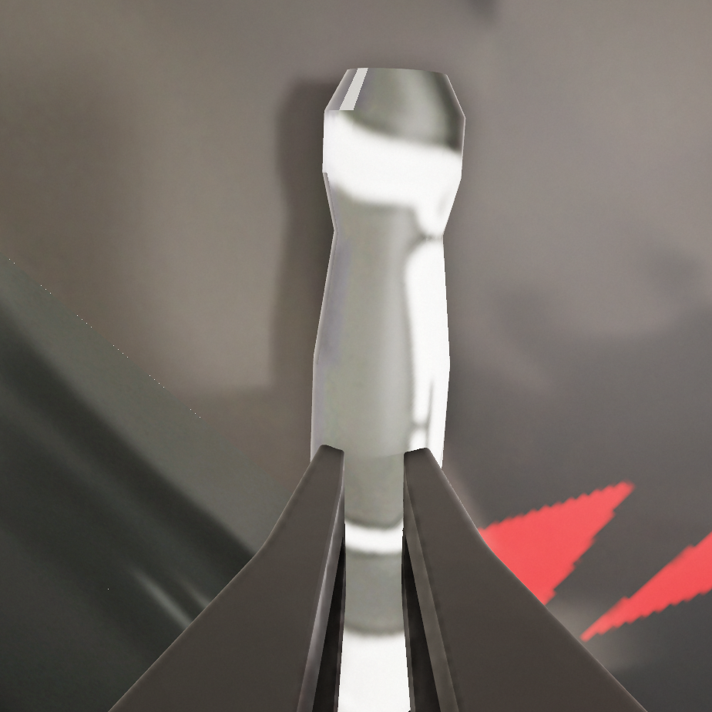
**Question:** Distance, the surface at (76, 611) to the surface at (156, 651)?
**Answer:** 0.7 inches

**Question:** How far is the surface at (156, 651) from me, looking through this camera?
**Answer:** 6.3 inches

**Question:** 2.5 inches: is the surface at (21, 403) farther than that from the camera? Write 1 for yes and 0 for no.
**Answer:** 1

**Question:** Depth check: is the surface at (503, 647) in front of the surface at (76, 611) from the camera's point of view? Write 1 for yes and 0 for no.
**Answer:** 1

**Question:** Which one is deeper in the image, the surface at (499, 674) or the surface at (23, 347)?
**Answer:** The surface at (23, 347)

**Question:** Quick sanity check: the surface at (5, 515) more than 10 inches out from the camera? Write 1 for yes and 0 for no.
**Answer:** 0

